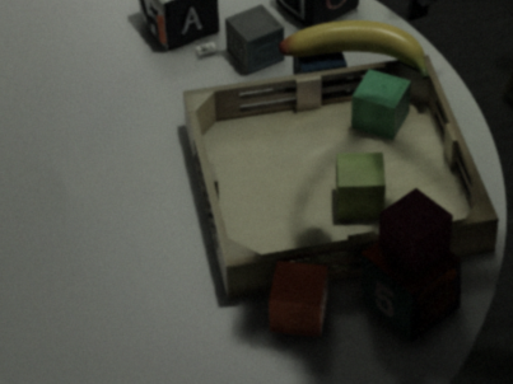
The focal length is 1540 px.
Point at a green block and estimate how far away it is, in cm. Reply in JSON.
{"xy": [388, 96], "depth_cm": 179.8}
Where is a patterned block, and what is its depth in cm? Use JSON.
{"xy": [393, 282], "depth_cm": 155.7}
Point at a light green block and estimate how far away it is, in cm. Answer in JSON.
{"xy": [353, 193], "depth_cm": 169.4}
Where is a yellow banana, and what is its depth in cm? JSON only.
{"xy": [405, 51], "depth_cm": 182.4}
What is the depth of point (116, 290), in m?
1.634
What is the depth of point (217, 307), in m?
1.623
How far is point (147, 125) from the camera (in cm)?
182.6
